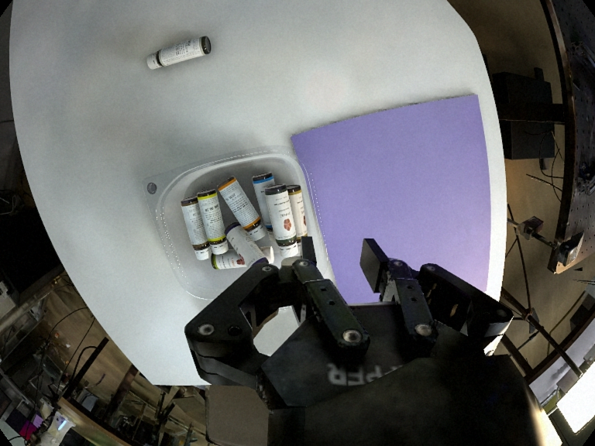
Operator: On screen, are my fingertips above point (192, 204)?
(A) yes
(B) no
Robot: (B) no
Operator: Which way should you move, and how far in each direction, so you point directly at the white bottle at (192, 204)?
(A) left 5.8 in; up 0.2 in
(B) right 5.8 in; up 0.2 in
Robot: (A) left 5.8 in; up 0.2 in
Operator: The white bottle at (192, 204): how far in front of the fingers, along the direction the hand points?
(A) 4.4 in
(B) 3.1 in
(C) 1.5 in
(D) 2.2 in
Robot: (A) 4.4 in
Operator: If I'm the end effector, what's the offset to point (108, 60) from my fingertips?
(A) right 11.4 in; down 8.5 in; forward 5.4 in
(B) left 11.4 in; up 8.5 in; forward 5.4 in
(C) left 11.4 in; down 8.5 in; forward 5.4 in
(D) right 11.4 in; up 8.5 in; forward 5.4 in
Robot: (B) left 11.4 in; up 8.5 in; forward 5.4 in
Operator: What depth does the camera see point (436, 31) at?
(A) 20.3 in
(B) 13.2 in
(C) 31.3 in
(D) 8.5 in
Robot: (D) 8.5 in
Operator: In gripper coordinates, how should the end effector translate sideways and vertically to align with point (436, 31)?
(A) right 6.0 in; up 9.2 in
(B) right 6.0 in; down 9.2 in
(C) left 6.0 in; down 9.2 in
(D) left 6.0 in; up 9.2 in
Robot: (A) right 6.0 in; up 9.2 in
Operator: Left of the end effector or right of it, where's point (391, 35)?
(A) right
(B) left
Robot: (A) right
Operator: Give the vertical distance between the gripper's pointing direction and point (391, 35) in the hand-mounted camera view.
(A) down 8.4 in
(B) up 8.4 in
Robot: (B) up 8.4 in
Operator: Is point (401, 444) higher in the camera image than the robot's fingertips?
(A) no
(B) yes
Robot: (A) no
